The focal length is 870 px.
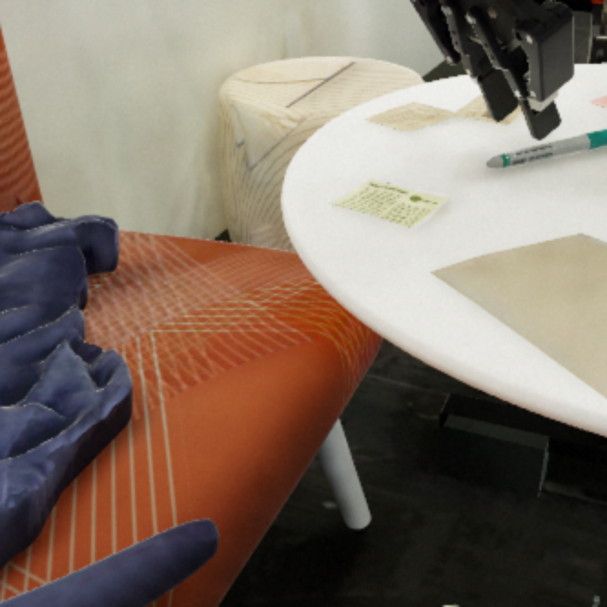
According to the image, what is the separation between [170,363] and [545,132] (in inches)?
19.47

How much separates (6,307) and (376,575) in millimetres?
624

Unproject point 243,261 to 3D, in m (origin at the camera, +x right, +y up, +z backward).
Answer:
(-0.077, 0.053, -1.131)

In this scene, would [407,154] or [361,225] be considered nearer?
[361,225]

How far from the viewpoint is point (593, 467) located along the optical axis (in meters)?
1.387

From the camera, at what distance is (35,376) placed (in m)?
0.854

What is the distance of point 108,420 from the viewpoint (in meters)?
0.792

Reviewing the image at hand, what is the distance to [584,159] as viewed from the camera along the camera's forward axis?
2.037ft

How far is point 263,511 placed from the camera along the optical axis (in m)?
0.815

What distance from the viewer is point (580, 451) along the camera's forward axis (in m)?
1.293

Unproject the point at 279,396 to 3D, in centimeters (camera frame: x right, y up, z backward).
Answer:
(-2.3, -9.4, -87.2)

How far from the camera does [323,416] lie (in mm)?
933

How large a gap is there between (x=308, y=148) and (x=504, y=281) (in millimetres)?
242

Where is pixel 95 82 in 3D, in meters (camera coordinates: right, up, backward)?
(-0.353, 0.374, -1.521)

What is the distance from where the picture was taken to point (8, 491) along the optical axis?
671 mm

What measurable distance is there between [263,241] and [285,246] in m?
0.052

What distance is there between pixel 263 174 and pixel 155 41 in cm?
31.2

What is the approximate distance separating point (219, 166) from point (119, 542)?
1.332 metres

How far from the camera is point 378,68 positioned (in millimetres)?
1881
